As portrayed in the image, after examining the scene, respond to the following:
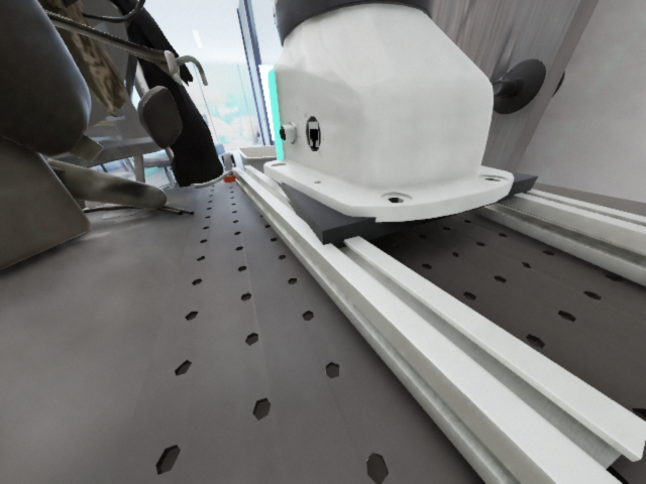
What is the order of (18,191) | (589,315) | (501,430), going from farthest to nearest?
1. (18,191)
2. (589,315)
3. (501,430)

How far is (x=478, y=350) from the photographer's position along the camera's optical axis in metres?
0.055

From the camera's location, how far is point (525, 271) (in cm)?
10.6

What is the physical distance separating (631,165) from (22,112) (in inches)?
35.54

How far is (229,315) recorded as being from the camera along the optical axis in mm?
90

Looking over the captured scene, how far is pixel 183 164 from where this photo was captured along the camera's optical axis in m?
0.497

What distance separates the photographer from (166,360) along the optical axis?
0.074m

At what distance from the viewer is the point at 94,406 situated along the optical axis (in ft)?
0.238

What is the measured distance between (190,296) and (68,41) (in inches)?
15.20

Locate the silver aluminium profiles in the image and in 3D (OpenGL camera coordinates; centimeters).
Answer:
(400, 315), at (2.4, -2.3, -5.9)

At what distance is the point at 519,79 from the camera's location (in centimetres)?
38.3

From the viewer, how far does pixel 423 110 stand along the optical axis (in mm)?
96

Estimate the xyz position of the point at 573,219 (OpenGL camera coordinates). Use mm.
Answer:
(147, 13, -111)

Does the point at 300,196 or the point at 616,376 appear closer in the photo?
the point at 616,376

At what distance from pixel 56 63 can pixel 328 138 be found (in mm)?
198

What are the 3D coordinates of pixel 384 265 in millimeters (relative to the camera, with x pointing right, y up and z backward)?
(26, -10, -79)

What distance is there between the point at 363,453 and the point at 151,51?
30.2cm

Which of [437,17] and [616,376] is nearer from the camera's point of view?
[616,376]
